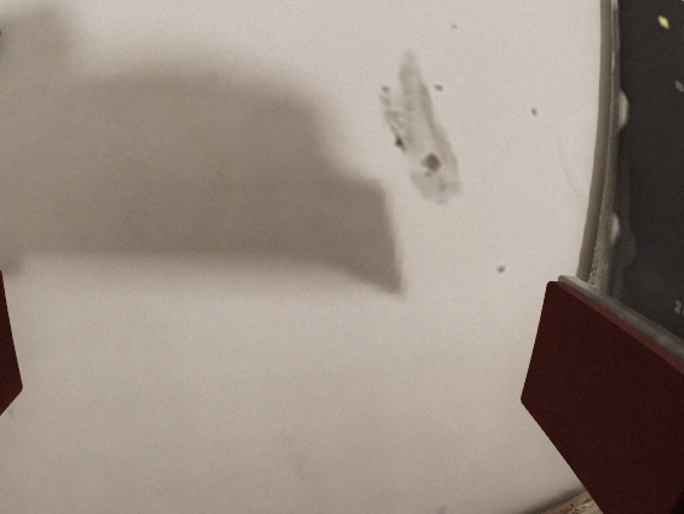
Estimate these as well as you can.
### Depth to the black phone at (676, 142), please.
130 mm.

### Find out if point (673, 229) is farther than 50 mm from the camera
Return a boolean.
True

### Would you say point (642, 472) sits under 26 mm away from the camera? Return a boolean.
False

